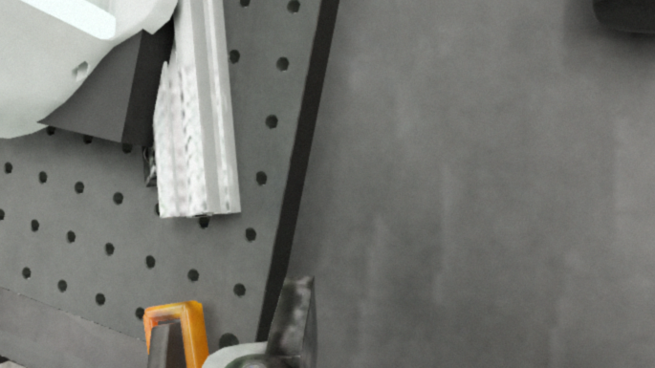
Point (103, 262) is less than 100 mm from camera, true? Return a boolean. False
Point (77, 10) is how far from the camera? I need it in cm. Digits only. 25.5
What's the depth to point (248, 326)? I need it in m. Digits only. 0.291
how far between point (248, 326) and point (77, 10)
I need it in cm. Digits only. 14.5
